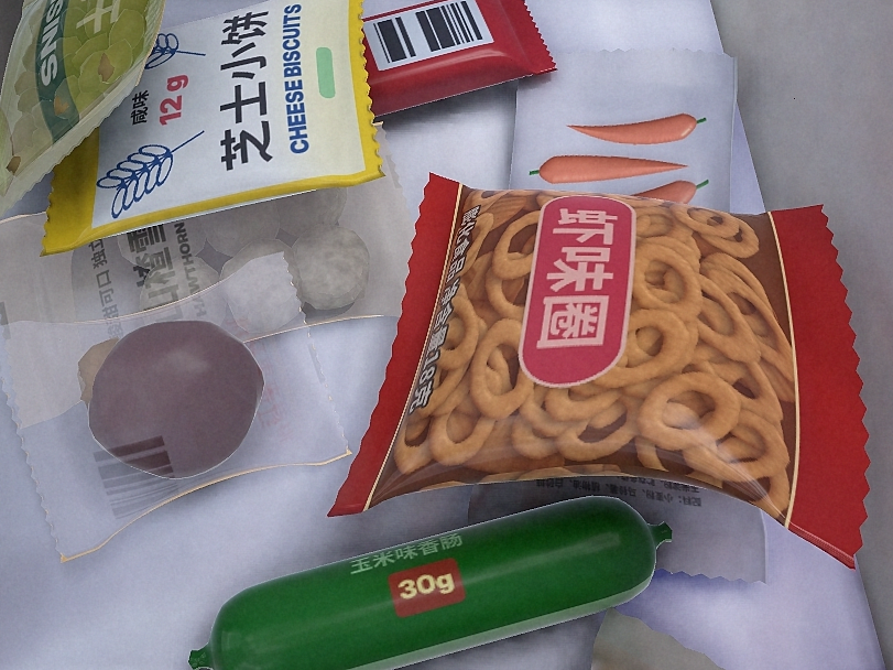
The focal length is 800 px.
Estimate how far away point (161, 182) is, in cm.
17.5
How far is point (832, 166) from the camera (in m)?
0.18
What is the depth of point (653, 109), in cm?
20.3
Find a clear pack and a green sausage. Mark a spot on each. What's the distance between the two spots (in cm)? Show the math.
Clear pack: pixel (106, 421), depth ≈ 15.4 cm
Green sausage: pixel (412, 606), depth ≈ 14.5 cm
Difference in the image plane ≈ 6.6 cm
Depth difference = 15.4 − 14.5 = 0.9 cm
Distance = √(difference in the image plane² + depth difference²) = √(6.6² + 0.9²) = 6.7 cm
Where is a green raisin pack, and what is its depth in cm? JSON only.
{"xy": [68, 95], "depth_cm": 16.0}
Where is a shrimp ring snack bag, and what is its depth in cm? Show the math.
Location: (566, 311)
Opposite edges: (393, 342), (861, 390)
Apparent span = √((861 − 393)² + (390 − 342)²) = 470 px
Actual span ≈ 8.0 cm
Depth = focal length × actual span / apparent span = 800 × 8.0 / 470 = 13.6 cm
